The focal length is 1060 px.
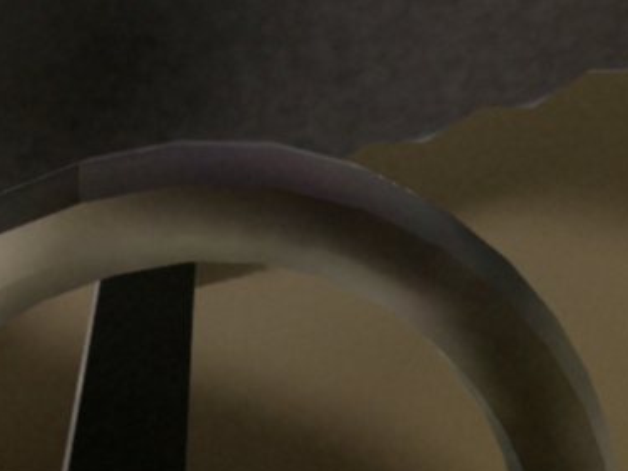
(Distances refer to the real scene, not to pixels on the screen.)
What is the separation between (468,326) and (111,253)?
0.02m

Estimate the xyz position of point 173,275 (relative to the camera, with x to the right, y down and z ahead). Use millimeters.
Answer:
(-77, 22, 575)

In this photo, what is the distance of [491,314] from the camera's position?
0.230ft

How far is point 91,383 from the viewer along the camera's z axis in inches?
19.18

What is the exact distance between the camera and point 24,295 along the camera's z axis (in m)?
0.07

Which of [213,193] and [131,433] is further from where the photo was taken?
[131,433]

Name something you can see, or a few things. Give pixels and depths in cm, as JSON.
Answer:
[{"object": "grey ring", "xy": [575, 466], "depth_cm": 7.8}]

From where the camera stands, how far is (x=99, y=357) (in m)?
0.50

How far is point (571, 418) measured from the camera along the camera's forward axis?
0.249 ft

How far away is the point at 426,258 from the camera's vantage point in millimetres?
67

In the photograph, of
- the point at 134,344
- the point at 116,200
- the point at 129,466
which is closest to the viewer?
the point at 116,200

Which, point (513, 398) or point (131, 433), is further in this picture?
point (131, 433)

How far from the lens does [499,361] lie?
0.234ft

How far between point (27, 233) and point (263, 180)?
0.01 meters

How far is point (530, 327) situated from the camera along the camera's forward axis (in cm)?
7.1

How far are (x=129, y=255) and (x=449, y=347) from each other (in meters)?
0.02

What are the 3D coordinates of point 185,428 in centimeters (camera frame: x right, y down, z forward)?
(-5.9, 8.8, 48.2)
